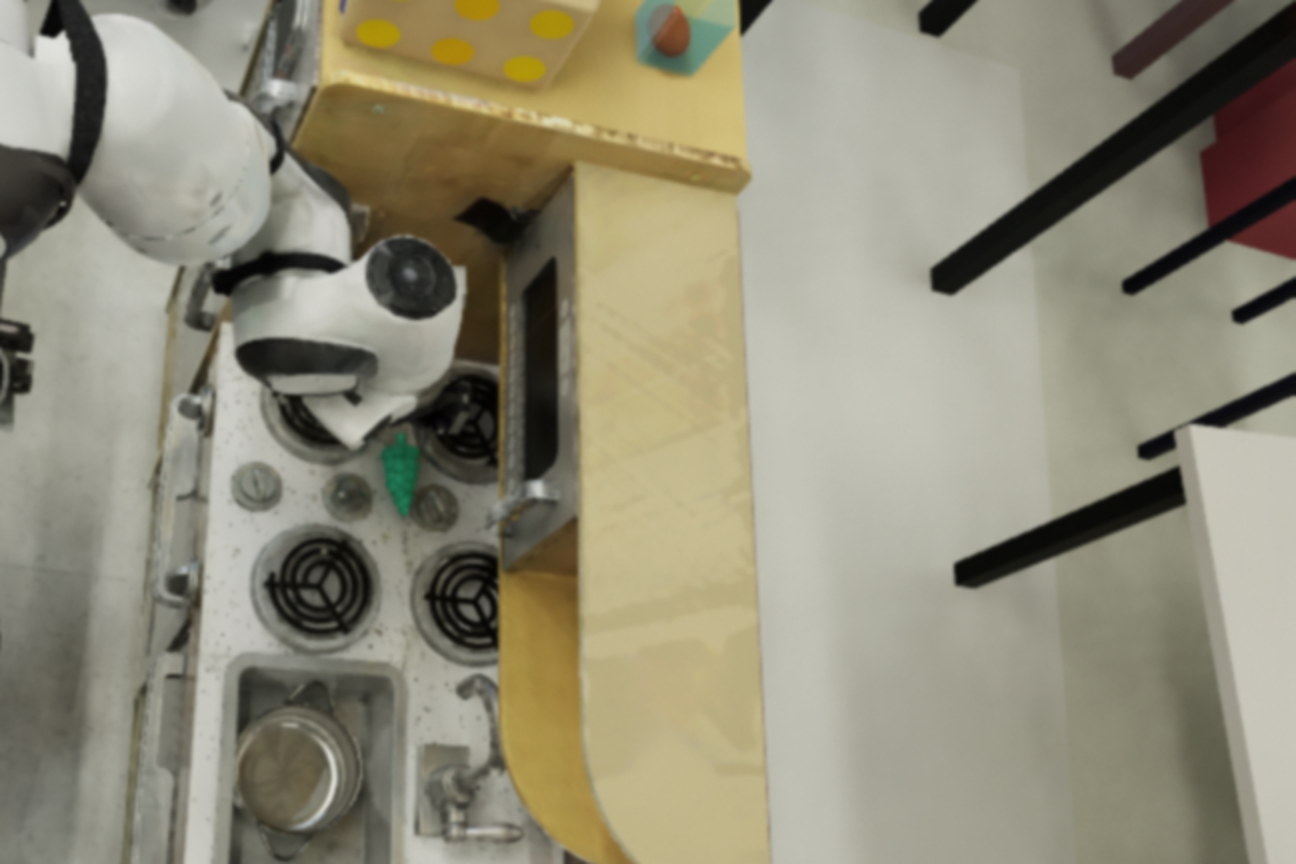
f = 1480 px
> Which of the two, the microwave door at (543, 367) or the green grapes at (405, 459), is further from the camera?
the green grapes
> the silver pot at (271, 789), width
about 0.13 metres
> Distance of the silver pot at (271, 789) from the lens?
about 1.50 metres
